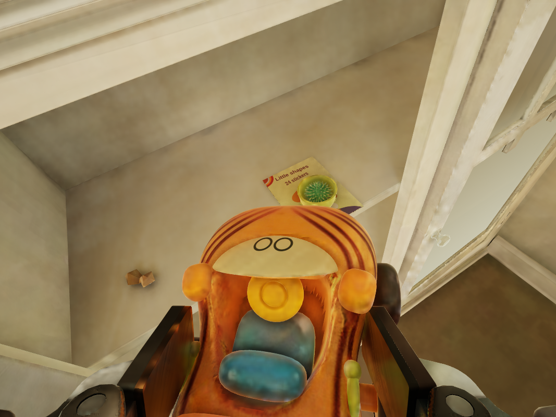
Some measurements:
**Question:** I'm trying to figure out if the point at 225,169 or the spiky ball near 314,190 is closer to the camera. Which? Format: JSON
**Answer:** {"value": "spiky ball near 314,190"}

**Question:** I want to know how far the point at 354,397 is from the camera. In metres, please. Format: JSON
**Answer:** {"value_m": 0.084}

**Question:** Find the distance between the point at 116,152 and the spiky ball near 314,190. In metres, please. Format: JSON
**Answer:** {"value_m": 0.419}

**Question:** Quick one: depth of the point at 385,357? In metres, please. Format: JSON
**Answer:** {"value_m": 0.083}

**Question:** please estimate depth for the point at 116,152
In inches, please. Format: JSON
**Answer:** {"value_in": 22.3}

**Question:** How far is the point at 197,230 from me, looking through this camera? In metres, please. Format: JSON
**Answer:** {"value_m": 0.442}

